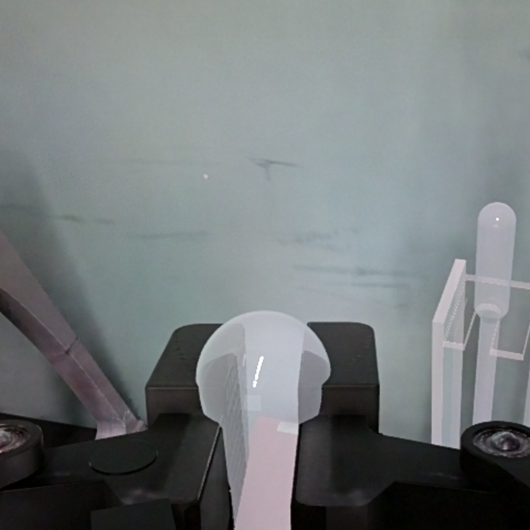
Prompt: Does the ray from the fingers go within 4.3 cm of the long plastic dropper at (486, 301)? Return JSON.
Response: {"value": false}

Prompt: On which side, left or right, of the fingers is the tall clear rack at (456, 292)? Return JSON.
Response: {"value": "right"}

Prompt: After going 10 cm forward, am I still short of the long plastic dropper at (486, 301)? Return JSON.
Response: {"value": true}

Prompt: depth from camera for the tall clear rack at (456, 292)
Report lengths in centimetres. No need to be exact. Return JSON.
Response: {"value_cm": 33}

